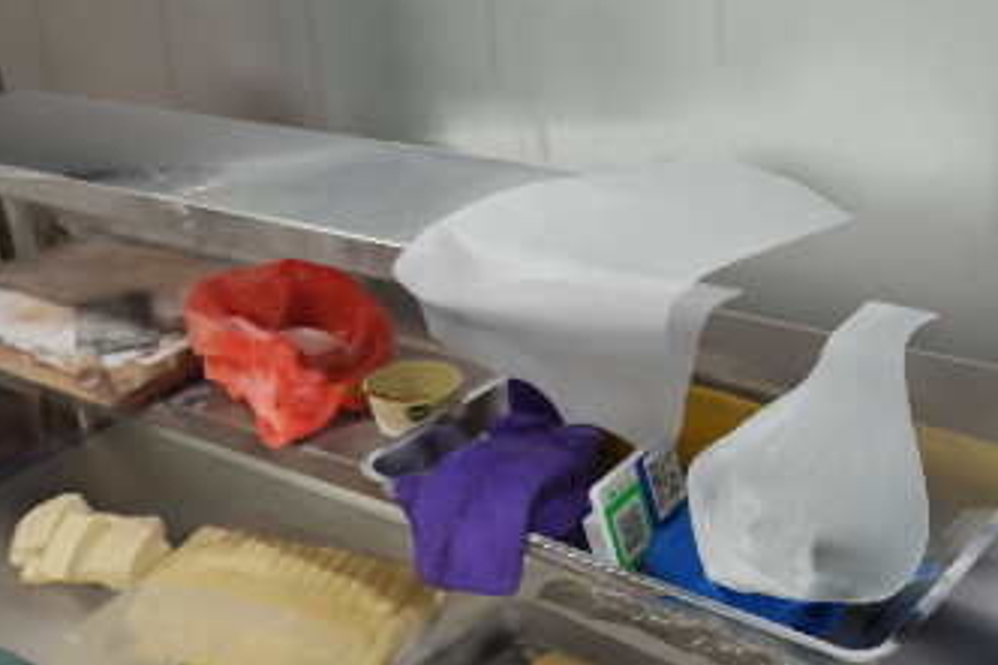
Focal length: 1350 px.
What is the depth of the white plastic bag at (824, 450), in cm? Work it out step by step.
Physical size ≈ 16.6 cm
Edge pixels: (710, 446), (919, 454)
Apparent size = √((919 − 710)² + (454 − 446)²) = 209 px
Distance = focal length × physical size ÷ apparent size = 1350 × 16.6 ÷ 209 = 107.2 cm
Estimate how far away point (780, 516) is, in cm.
107.3
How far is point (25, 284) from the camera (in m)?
2.00
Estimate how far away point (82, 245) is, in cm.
214.1
